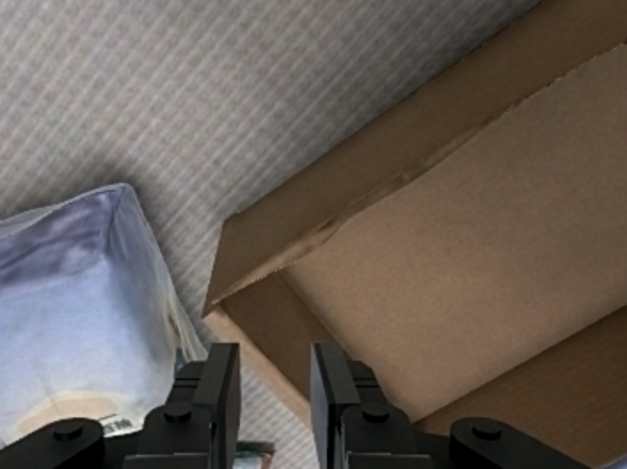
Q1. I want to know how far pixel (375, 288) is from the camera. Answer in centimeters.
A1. 42.2 cm

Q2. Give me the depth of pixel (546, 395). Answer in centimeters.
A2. 45.2 cm

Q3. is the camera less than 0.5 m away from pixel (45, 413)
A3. yes

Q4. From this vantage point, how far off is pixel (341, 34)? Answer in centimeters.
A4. 33.6 cm

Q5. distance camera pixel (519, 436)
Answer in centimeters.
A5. 10.4 cm

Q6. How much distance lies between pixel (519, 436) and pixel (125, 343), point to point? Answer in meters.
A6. 0.233 m

